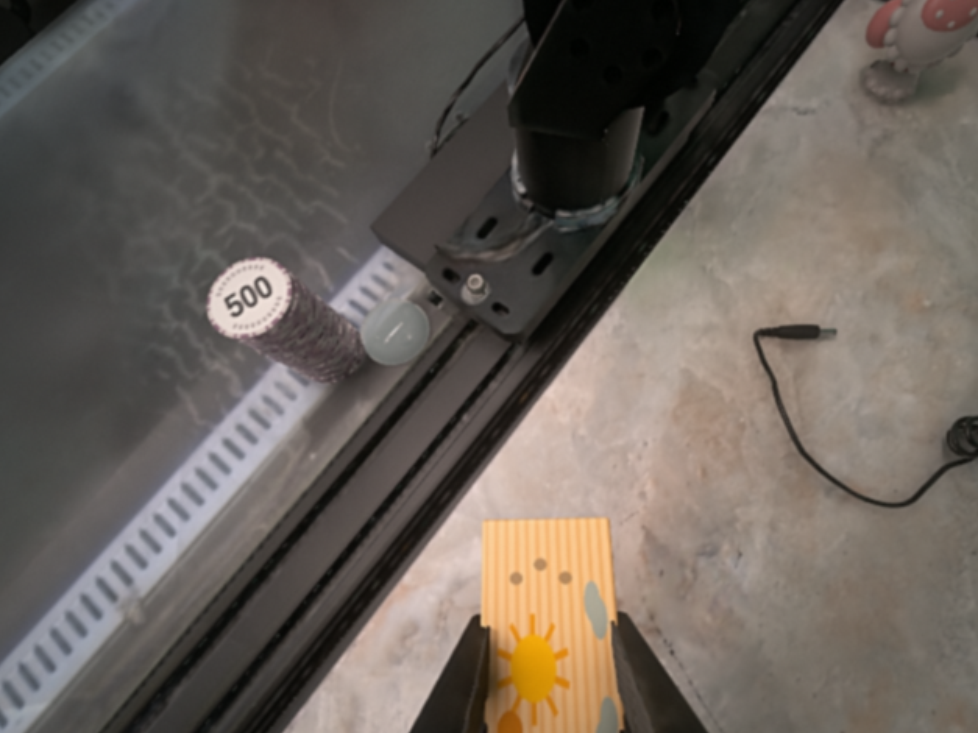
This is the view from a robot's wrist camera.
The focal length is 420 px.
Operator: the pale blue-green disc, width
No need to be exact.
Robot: roughly 0.04 m
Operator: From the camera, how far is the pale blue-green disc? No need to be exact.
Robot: roughly 0.24 m
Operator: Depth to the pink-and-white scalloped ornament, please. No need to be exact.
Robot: roughly 0.22 m
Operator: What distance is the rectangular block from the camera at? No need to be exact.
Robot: roughly 0.08 m
